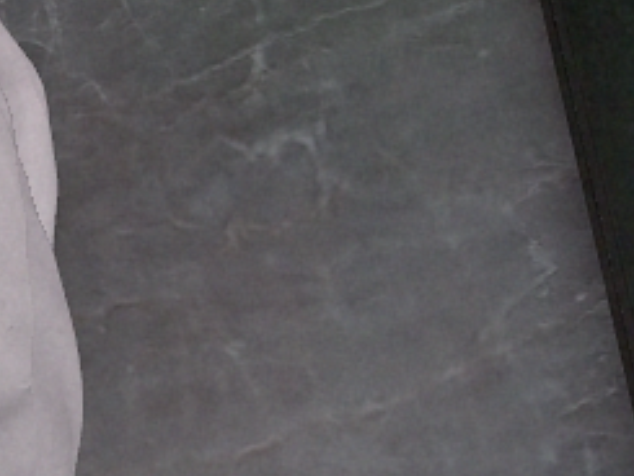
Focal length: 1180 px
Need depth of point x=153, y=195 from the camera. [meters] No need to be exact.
It's 0.38 meters away.
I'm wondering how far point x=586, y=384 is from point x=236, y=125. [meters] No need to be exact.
Looks like 0.14 meters.
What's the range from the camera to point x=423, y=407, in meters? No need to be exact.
0.39 meters, roughly.
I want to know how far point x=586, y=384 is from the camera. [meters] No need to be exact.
The depth is 0.40 meters.
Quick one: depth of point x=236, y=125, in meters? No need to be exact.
I'd say 0.39 meters.
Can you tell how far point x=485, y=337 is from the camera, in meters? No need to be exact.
0.39 meters, roughly.
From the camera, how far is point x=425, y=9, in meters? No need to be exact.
0.39 meters.
